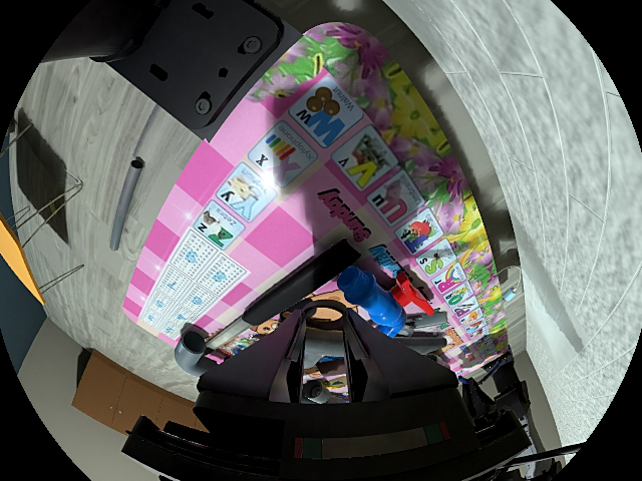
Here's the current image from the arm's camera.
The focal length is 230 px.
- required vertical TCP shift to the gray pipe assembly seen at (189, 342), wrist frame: down: 112 mm
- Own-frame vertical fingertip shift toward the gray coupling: down
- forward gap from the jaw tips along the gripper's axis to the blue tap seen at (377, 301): 32 mm
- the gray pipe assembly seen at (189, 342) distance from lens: 233 mm
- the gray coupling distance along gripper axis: 100 mm
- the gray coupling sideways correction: right: 3 mm
